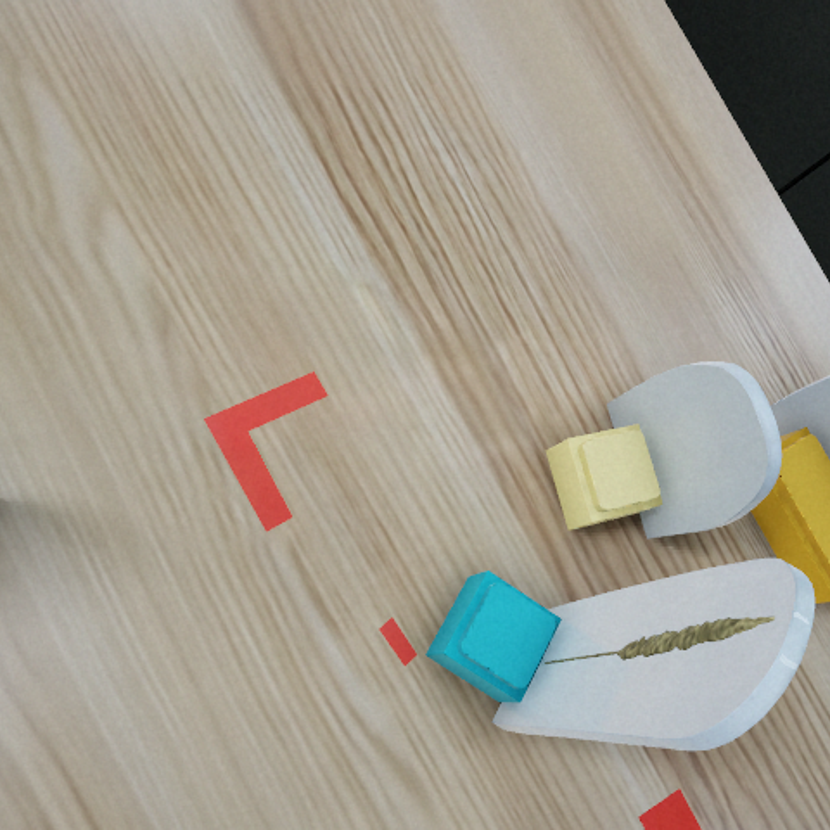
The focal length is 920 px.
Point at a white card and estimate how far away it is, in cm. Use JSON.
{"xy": [689, 417], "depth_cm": 32.0}
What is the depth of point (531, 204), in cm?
38.3
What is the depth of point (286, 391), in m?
0.322
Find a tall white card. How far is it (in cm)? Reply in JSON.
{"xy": [670, 637], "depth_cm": 23.7}
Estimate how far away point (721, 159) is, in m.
0.430
